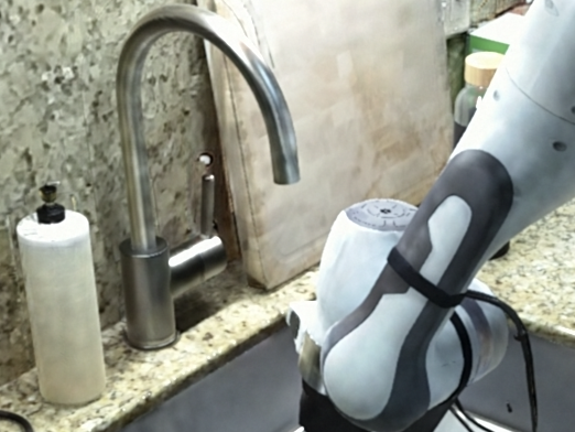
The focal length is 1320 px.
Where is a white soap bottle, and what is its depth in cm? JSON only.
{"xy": [67, 333], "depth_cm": 119.1}
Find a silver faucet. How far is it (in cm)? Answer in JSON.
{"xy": [143, 224], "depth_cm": 126.6}
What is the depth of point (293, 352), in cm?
143.2
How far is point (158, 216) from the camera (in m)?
1.37
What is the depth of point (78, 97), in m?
1.23
